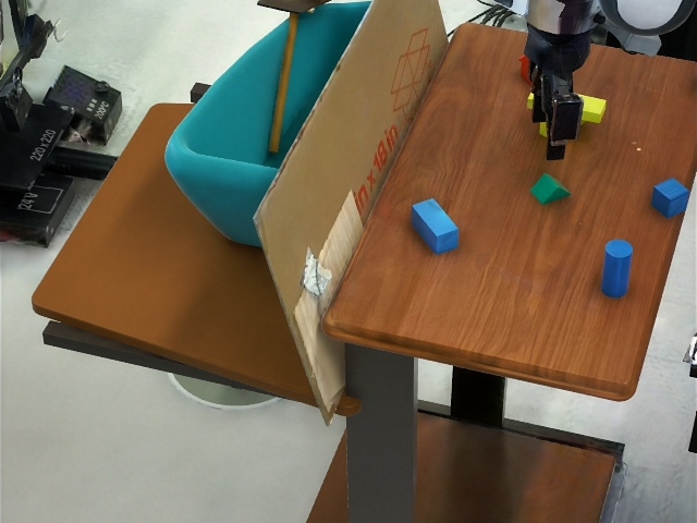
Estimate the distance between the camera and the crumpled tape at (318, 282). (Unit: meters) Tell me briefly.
Somewhere near 2.11 m.

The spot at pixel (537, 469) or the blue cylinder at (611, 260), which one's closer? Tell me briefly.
The blue cylinder at (611, 260) is closer.

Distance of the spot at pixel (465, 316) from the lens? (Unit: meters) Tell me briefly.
Around 2.09 m.

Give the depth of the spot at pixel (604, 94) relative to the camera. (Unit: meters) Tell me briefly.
Depth: 2.39 m.

